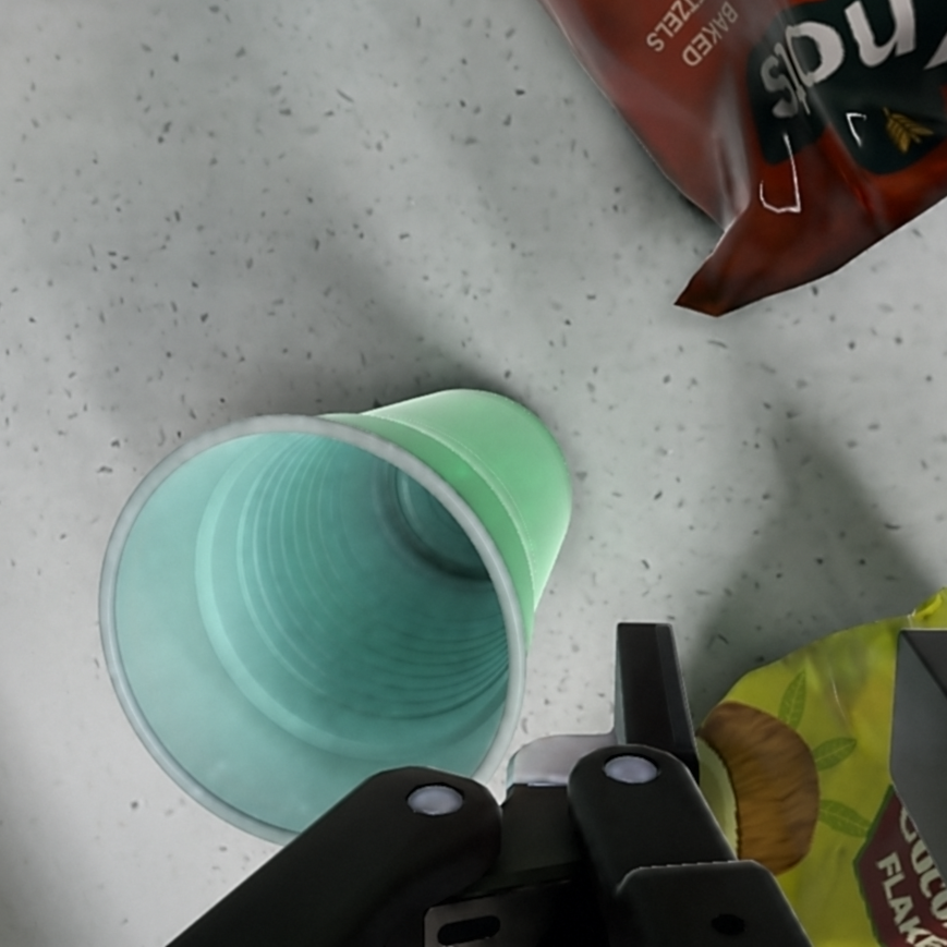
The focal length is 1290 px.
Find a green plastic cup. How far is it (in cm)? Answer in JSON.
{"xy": [237, 562], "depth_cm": 30.8}
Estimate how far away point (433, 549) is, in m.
0.374
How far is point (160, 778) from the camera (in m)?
0.419
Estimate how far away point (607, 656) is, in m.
0.367
